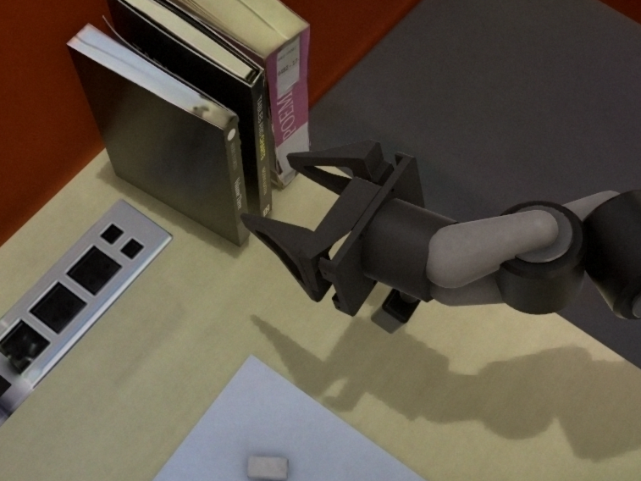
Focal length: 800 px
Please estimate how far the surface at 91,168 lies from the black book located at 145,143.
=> 133 mm.
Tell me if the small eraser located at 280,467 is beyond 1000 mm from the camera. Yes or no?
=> No.
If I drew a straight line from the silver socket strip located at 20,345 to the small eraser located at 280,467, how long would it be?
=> 250 mm.
